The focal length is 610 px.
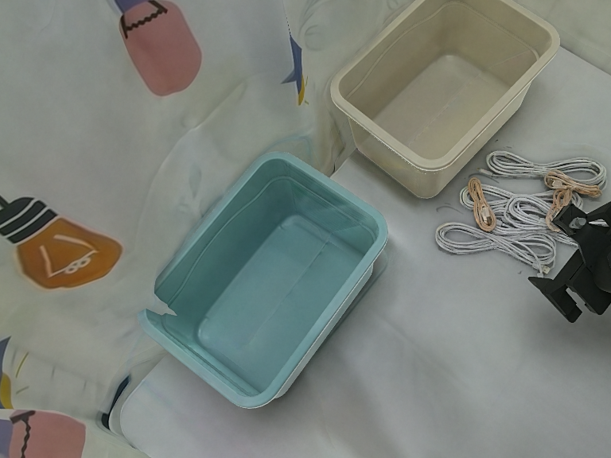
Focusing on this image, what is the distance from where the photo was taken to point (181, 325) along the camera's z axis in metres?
0.908

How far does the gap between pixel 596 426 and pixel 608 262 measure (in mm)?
301

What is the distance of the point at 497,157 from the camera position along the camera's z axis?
100.3 cm

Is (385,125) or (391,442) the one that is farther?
(385,125)

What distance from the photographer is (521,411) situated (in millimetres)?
861

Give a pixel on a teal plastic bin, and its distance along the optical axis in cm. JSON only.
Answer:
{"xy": [286, 262], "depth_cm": 98.5}

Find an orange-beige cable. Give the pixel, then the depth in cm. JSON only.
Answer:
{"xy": [566, 180], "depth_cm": 95.3}

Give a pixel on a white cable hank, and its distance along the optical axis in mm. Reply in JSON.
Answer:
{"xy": [493, 231], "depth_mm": 951}

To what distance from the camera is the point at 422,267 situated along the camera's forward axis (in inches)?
37.69

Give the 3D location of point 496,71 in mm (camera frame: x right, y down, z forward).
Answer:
(332, -275, 1042)

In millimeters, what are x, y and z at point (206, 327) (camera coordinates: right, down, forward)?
(-153, 154, 961)

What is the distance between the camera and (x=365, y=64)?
36.76 inches

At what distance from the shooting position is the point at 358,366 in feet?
2.997

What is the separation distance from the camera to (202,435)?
2.970ft

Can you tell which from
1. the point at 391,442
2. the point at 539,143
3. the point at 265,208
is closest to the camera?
the point at 391,442

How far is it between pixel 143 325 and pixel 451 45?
2.322 feet

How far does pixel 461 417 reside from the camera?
868 millimetres

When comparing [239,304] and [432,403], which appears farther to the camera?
[239,304]

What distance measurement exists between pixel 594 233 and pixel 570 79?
474 mm

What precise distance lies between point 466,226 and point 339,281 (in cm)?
22.1

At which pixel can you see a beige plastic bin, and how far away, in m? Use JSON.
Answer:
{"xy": [422, 70], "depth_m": 1.080}
